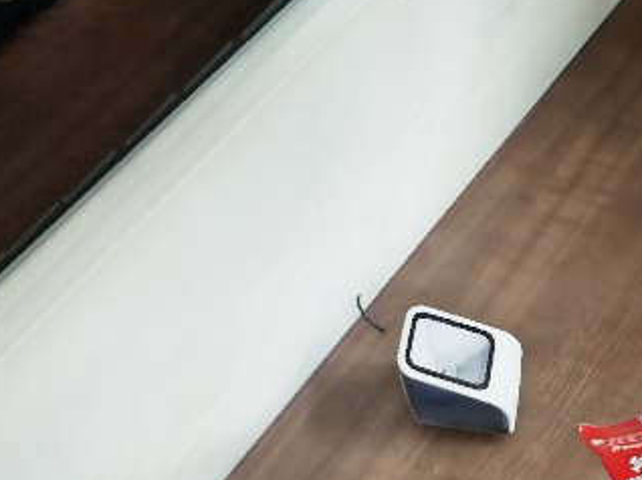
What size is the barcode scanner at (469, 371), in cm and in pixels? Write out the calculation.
Actual size ≈ 11.9 cm
Opposite edges: (398, 361), (518, 378)
Size in pixels = √((518 - 398)² + (378 - 361)²) = 121 px
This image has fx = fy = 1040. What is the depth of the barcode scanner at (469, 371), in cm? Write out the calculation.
Depth = focal length · actual size / size in pixels = 1040 · 11.9 / 121 = 102.3 cm
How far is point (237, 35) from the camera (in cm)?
85.3
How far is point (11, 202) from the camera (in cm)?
72.5
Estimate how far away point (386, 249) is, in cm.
113.3
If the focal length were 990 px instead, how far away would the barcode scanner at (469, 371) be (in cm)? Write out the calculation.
Depth = focal length · actual size / size in pixels = 990 · 11.9 / 121 = 97.4 cm
